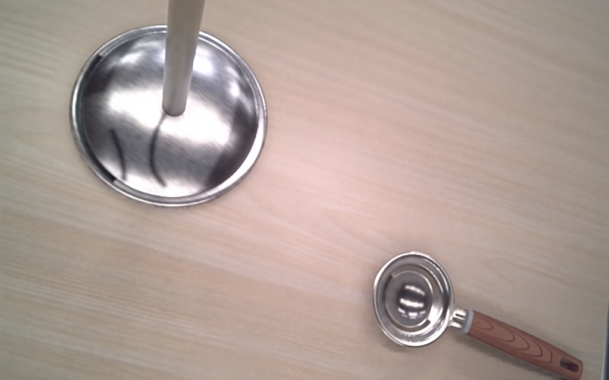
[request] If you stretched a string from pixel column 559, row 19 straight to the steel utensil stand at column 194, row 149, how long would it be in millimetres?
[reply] 391 mm
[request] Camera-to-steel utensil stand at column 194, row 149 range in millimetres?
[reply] 418 mm
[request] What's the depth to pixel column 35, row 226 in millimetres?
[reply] 394 mm
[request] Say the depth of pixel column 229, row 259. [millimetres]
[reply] 425 mm
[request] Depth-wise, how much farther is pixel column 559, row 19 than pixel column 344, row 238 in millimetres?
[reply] 106 mm
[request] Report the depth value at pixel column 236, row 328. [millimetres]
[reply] 416 mm
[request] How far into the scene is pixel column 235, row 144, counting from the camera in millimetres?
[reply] 433 mm
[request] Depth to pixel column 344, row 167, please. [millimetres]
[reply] 465 mm
